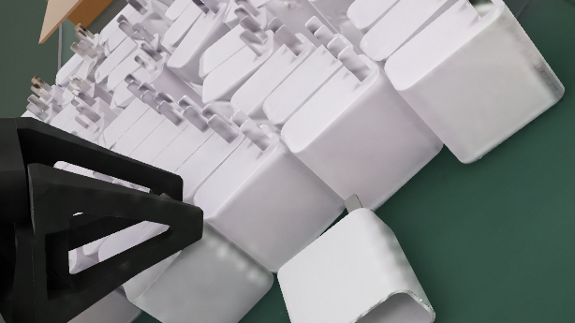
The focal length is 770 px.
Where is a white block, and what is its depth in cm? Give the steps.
Location: (460, 81)
Opposite edges: (429, 24), (522, 127)
Span in pixels = √((522 − 429)² + (127 − 24)²) = 139 px
Actual span ≈ 5.7 cm
Depth = focal length × actual span / span in pixels = 770 × 5.7 / 139 = 31.6 cm
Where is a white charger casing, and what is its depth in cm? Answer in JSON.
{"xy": [328, 298], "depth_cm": 30.1}
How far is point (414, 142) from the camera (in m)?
0.339
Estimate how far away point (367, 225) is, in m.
0.311
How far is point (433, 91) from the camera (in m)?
0.302
